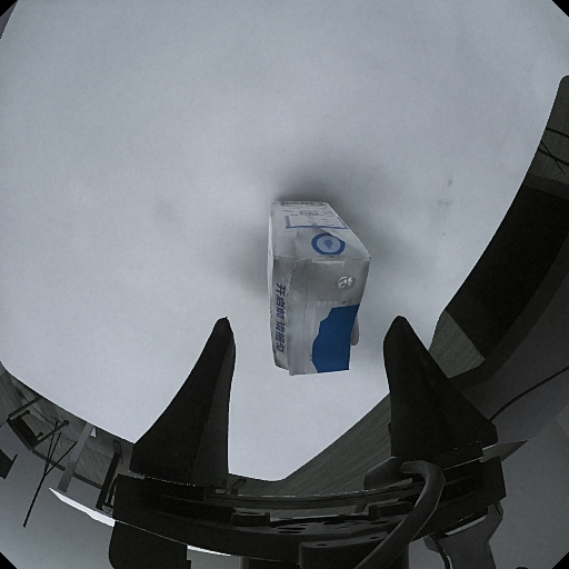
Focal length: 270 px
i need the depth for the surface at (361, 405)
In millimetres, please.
about 305 millimetres

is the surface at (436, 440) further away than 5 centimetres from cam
yes

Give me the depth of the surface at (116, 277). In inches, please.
about 8.5 inches

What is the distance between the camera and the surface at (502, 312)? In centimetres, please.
about 38.8 centimetres

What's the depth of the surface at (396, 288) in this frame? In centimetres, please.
about 22.6 centimetres

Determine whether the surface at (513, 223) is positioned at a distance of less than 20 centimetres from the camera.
no

